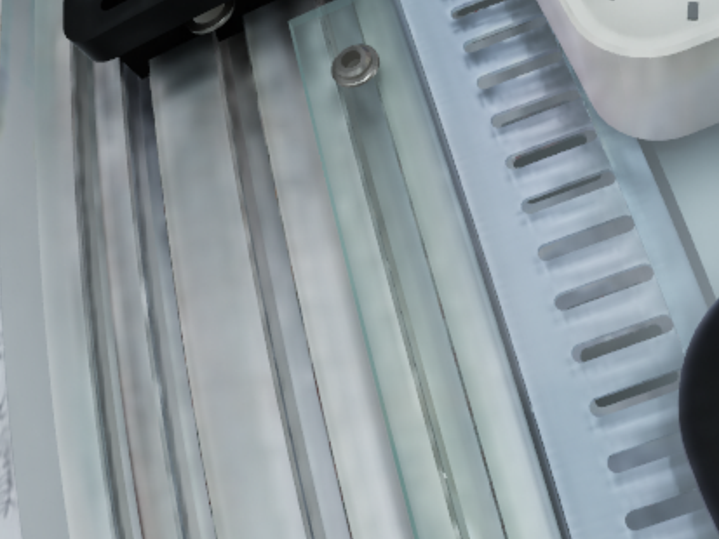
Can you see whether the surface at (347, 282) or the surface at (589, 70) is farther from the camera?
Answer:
surface at (347, 282)
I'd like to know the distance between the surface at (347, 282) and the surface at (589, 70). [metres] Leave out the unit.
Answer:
0.068
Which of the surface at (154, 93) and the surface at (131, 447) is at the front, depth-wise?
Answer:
surface at (131, 447)
